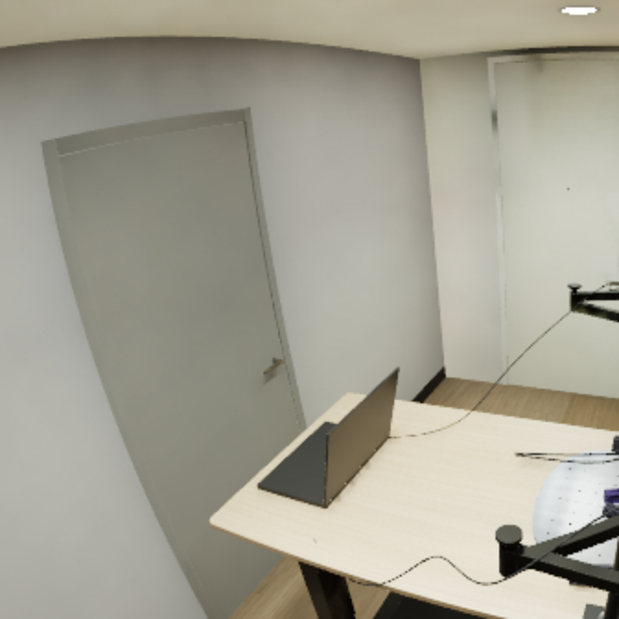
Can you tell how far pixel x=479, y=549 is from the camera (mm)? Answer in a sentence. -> I'd estimate 964 mm.
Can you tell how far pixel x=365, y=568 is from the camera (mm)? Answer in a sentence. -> I'd estimate 991 mm.
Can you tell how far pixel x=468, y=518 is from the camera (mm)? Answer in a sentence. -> I'd estimate 1061 mm.
